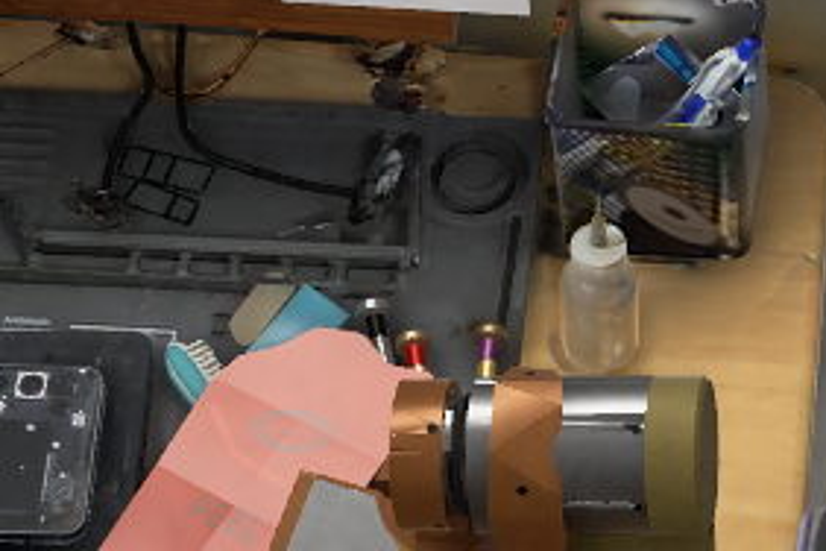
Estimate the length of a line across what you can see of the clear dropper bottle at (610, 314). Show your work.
Physical size ≈ 2.9 cm
Endpoints: (563, 317), (638, 313)
Size in the image = sqrt((638 - 563)^2 + (317 - 313)^2) = 75 px
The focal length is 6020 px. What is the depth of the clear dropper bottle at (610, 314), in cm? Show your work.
Distance = focal length * physical size / size in the image = 6020 * 2.9 / 75 = 232.8 cm
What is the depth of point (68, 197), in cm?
234.7
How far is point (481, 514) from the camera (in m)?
1.824
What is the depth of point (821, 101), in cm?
237.0
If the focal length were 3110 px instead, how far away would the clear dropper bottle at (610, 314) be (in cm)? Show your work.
Distance = focal length * physical size / size in the image = 3110 * 2.9 / 75 = 120.3 cm
